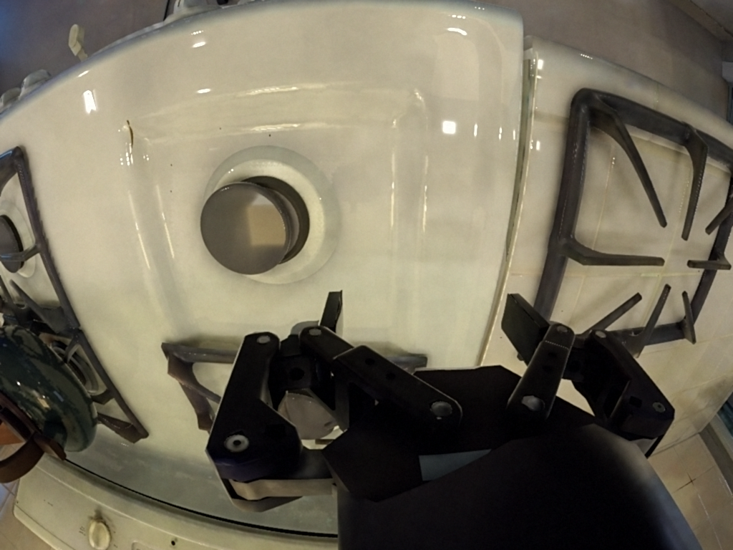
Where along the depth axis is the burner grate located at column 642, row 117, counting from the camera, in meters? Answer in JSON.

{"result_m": 0.149}

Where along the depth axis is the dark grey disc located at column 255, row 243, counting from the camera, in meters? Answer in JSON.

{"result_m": 0.221}

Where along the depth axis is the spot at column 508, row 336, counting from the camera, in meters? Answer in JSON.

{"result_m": 0.152}

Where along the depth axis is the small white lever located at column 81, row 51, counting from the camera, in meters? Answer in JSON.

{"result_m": 0.210}

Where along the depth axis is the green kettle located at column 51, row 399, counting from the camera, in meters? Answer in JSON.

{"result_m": 0.224}

